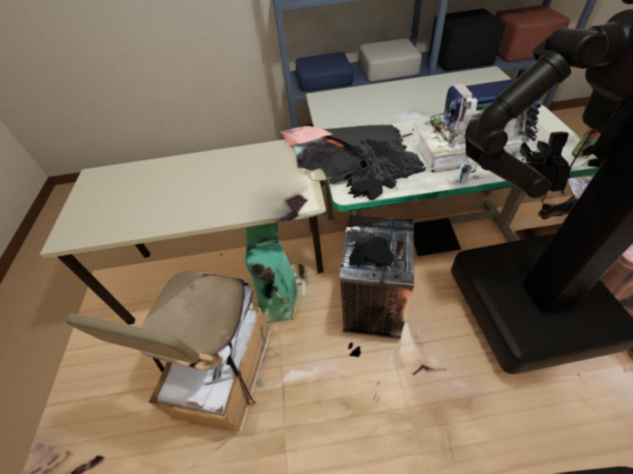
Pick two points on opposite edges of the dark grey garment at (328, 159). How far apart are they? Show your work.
Actual size ≈ 25.3 cm
Edges: (300, 169), (352, 152)
Size in the image = √((352 − 300)² + (169 − 152)²) = 55 px
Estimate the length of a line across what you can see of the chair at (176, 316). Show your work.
Actual size ≈ 43.7 cm
Edges: (158, 367), (193, 270)
Size in the image = √((193 − 158)² + (367 − 270)²) = 103 px
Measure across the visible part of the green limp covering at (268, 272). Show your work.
Actual size ≈ 18.5 cm
Edges: (252, 277), (290, 266)
Size in the image = √((290 − 252)² + (277 − 266)²) = 40 px
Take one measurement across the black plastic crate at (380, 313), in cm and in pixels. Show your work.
Actual size ≈ 29.3 cm
Edges: (339, 274), (414, 279)
Size in the image = √((414 − 339)² + (279 − 274)²) = 75 px
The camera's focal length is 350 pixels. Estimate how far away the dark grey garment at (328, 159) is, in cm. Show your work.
Distance = focal length × actual size / size in the image = 350 × 25.3 / 55 = 161.0 cm
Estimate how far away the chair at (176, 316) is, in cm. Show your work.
Distance = focal length × actual size / size in the image = 350 × 43.7 / 103 = 148.5 cm
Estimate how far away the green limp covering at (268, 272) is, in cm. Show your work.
Distance = focal length × actual size / size in the image = 350 × 18.5 / 40 = 161.9 cm
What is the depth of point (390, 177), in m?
1.50
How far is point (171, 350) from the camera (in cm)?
104.3
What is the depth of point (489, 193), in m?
2.37
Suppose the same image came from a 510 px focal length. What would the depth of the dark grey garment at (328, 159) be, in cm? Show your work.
Distance = focal length × actual size / size in the image = 510 × 25.3 / 55 = 234.6 cm
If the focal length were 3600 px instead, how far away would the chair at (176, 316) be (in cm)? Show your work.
Distance = focal length × actual size / size in the image = 3600 × 43.7 / 103 = 1527.4 cm
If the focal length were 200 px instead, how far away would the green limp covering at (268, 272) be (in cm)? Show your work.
Distance = focal length × actual size / size in the image = 200 × 18.5 / 40 = 92.5 cm
